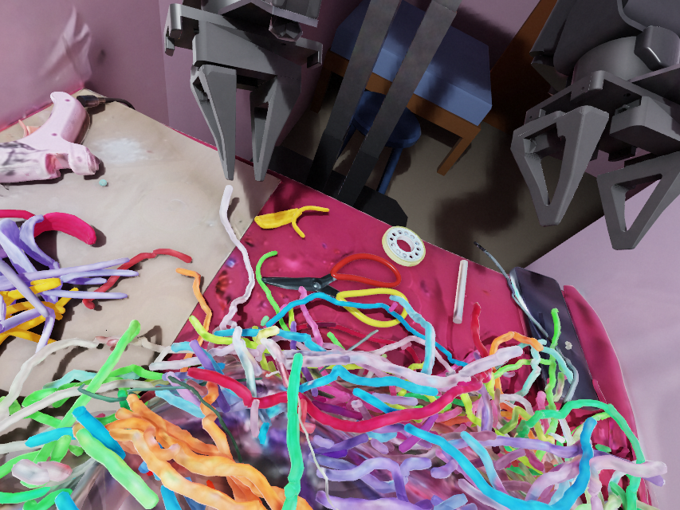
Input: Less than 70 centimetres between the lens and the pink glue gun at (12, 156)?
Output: Yes
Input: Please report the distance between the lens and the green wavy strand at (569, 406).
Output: 28.1 centimetres
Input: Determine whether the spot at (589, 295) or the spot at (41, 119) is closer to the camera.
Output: The spot at (41, 119)
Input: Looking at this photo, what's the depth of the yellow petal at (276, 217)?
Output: 37.9 centimetres
